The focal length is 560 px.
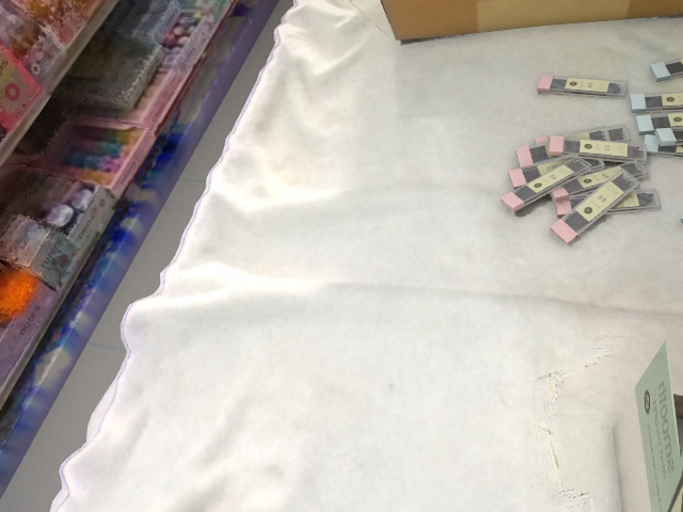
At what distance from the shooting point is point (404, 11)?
1.956ft

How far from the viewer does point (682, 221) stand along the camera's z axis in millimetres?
413

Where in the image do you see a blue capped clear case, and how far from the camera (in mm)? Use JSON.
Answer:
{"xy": [650, 121], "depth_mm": 464}

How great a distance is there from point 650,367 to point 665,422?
0.108ft

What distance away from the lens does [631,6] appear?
524 mm

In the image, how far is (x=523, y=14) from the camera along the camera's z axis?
561 mm

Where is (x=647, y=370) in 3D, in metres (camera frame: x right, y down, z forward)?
(0.146, 0.055, 0.267)

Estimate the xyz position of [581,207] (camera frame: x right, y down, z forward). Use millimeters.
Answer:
(185, -38, 431)

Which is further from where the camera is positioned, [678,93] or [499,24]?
[499,24]

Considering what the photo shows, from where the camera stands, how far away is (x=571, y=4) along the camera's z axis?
1.765ft

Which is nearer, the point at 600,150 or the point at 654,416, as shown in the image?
the point at 654,416

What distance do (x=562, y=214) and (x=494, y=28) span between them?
0.833ft

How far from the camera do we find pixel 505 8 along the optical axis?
56.0 cm

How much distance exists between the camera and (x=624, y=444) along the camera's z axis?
31.6cm

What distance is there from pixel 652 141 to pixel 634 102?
4.5 centimetres

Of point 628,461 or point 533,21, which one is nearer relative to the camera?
point 628,461

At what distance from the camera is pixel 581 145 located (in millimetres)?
456

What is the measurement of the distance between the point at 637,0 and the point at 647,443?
43.1 centimetres

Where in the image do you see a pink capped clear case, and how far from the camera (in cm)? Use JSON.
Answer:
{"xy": [616, 185], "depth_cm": 43.0}
